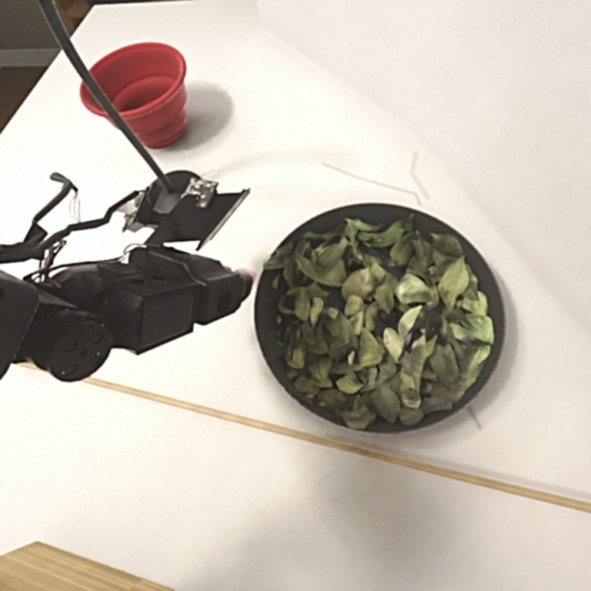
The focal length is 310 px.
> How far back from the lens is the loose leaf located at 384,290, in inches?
11.5 in
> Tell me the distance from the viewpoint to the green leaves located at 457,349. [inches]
10.9 in
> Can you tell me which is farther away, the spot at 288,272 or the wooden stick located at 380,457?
the spot at 288,272
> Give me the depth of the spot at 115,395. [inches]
12.0 in
